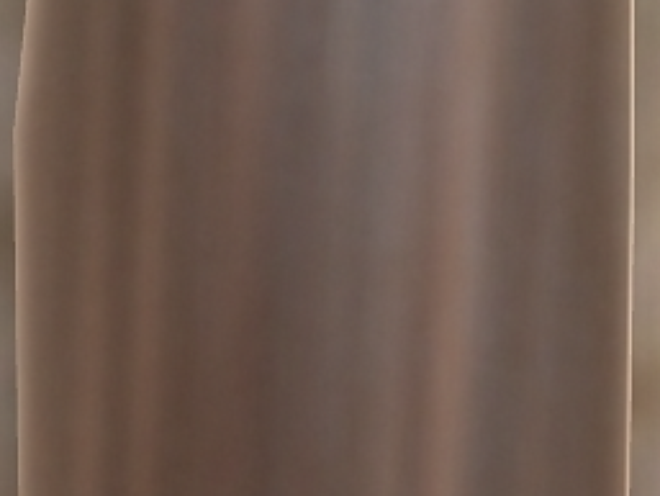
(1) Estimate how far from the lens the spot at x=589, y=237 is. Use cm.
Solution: About 9.5 centimeters.
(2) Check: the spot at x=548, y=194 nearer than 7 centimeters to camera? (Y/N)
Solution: N.
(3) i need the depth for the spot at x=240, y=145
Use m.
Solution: About 0.089 meters.
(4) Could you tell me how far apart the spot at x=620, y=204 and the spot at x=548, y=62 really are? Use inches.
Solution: About 0.4 inches.
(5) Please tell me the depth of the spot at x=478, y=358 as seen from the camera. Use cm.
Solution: About 9.1 centimeters.
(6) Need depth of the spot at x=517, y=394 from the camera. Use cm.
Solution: About 9.2 centimeters.
